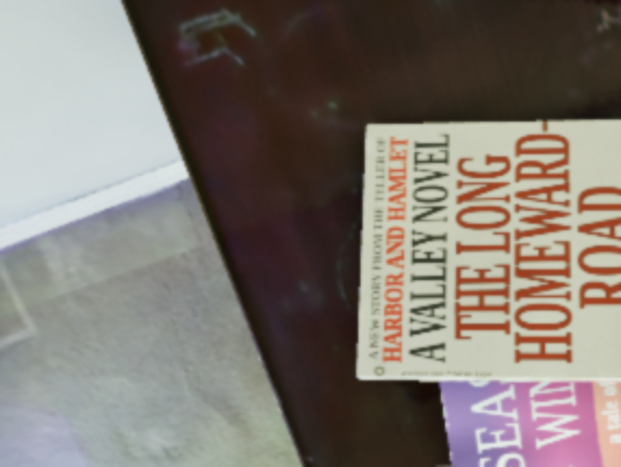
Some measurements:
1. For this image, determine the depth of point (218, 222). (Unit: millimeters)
Approximately 279 mm.
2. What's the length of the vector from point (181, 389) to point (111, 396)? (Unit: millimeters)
That's roughly 145 mm.
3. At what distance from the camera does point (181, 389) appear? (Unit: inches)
Point (181, 389) sits about 43.8 in away.
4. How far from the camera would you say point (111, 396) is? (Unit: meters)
Roughly 1.147 m.
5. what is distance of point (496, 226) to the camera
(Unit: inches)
8.1 in.
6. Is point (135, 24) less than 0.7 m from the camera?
yes
